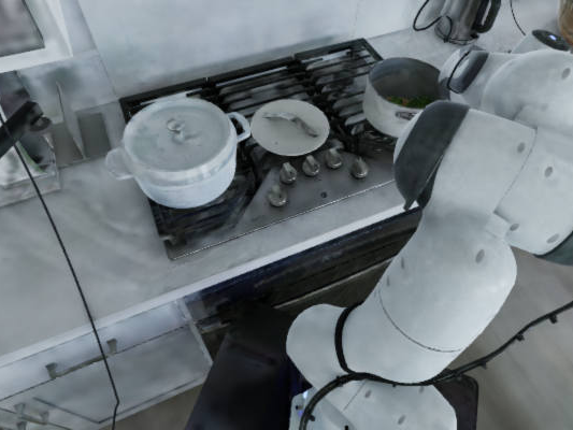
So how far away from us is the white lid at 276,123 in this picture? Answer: About 1038 millimetres.
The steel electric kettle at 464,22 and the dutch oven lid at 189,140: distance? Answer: 999 millimetres
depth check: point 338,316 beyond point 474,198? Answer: yes
